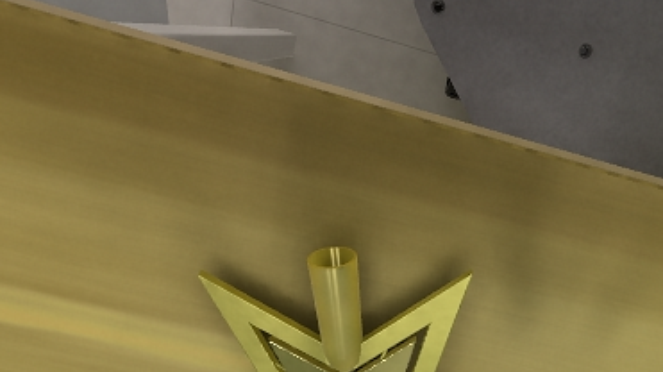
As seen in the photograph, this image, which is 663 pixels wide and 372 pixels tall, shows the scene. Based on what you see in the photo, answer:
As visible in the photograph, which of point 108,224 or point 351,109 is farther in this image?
point 108,224

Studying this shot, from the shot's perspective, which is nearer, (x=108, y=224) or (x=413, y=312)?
(x=413, y=312)

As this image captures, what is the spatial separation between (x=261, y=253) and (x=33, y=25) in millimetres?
92

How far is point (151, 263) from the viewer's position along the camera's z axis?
19.1 cm

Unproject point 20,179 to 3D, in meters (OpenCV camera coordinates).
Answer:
(-0.097, 0.000, 0.190)

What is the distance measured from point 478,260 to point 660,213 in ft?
0.205

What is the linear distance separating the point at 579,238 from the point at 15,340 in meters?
0.210

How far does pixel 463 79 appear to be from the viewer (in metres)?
0.476

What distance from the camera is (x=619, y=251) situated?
0.157 meters

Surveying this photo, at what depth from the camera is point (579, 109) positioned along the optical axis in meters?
0.461

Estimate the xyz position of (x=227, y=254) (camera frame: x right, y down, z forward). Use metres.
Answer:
(-0.033, 0.025, 0.185)

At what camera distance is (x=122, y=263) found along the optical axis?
0.193 metres

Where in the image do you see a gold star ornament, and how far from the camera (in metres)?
(335, 346), 0.169 metres

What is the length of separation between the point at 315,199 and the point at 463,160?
0.050 meters

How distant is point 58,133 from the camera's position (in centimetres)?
18.3

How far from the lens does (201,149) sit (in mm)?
176

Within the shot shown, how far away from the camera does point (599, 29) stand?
441mm
